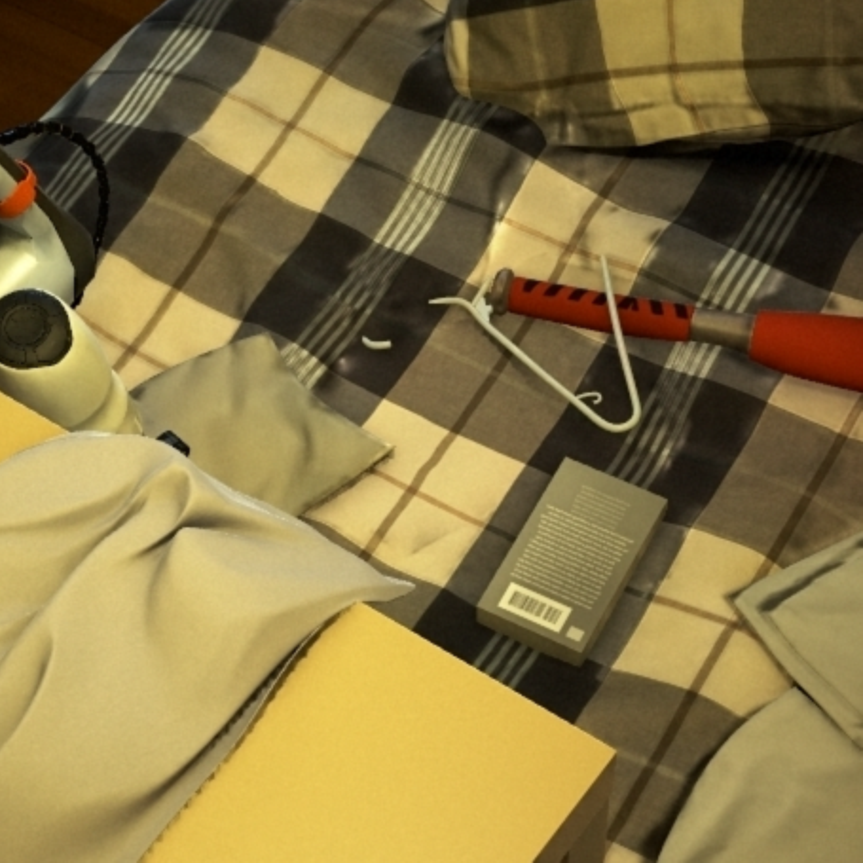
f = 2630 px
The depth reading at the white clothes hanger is 246 cm.
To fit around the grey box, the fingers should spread 10 cm.
